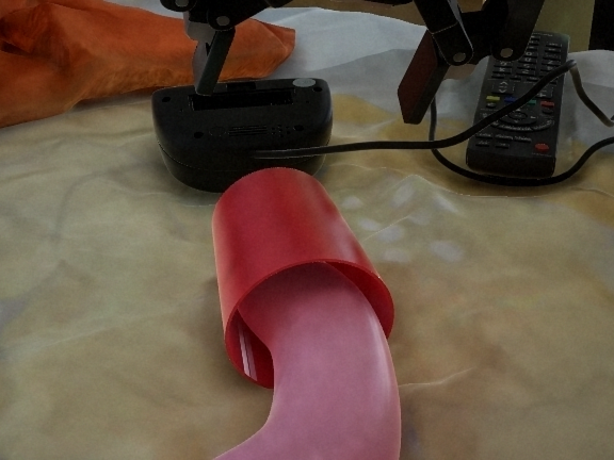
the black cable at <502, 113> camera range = 64.8 cm
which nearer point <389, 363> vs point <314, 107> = Point <389, 363>
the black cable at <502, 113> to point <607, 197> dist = 16.2 cm
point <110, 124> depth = 86.1 cm
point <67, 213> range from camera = 76.7 cm
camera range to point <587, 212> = 76.6 cm
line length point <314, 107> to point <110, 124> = 13.1 cm
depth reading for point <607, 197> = 78.7 cm
